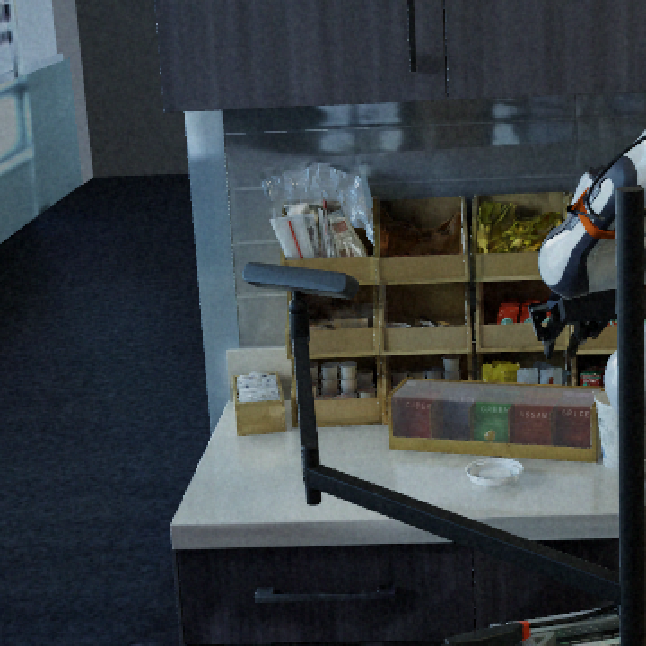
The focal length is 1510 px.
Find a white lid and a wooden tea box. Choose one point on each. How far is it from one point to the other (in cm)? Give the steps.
White lid: at (487, 476), depth ≈ 244.2 cm
Wooden tea box: at (460, 406), depth ≈ 252.6 cm
Gap across the image ≈ 11.5 cm
Depth gap = 252.6 − 244.2 = 8.4 cm
Total distance = √(gap across the image² + depth gap²) = √(11.5² + 8.4²) = 14.2 cm
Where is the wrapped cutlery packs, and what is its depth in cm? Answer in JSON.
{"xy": [313, 235], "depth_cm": 264.4}
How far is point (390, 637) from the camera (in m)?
2.363
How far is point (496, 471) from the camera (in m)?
2.445
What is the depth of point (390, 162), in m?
2.765
